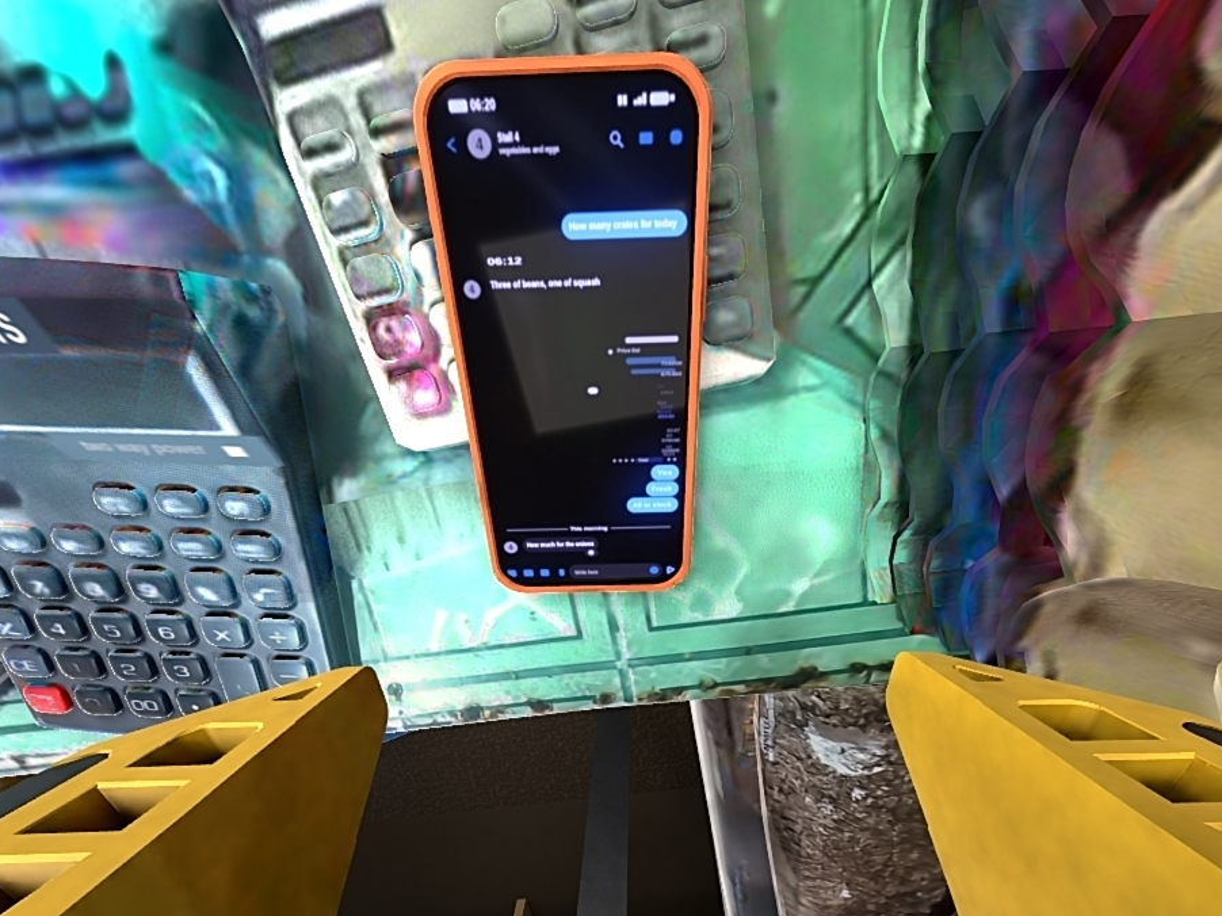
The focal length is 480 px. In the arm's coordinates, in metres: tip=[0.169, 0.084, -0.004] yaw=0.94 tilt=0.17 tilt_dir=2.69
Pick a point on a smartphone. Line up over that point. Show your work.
Smartphone: pixel (558, 235)
Spot straight below the gripper: (636, 520)
Error right in the image: about -0.020 m
Error up in the image: about 0.090 m
Image right, in the arm's axes = (cos(yaw), sin(yaw)) = (cos(0.94), sin(0.94)) = (0.590, 0.808)
Image up, in the arm's axes = (-sin(yaw), cos(yaw)) = (-0.808, 0.590)
Move = error right * image right + error up * image up = -0.020 * (0.590, 0.808) + 0.090 * (-0.808, 0.590) = (-0.085, 0.037) m
Target = tip + move = (0.169, 0.084) + (-0.085, 0.037) = (0.084, 0.121) m
Distance to move = sqrt((-0.085)^2 + 0.037^2) = 0.093 m
Lined up to begin with (within 0.02 m)? 0.093 >= 0.02, so no
